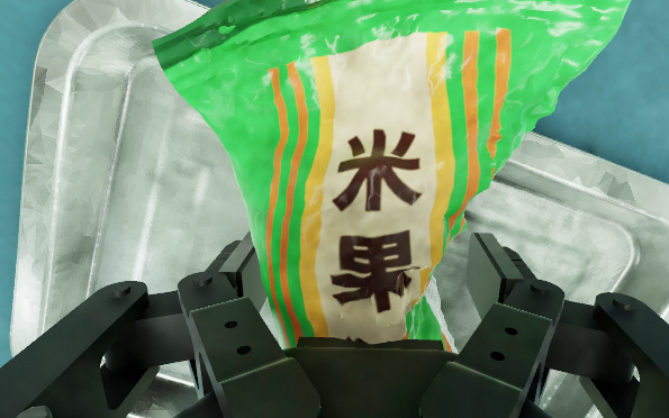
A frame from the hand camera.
[request] Which is nearest the camera out of the surface at 533,172 and the surface at 650,389?
[reply] the surface at 650,389
[request] Estimate the camera's range to the surface at 457,45. Report lengths in centimetres.
[reply] approximately 8.9 centimetres
[request] Compare the depth of the surface at 109,88 and the surface at 365,144; which is closer to the camera?
[reply] the surface at 365,144
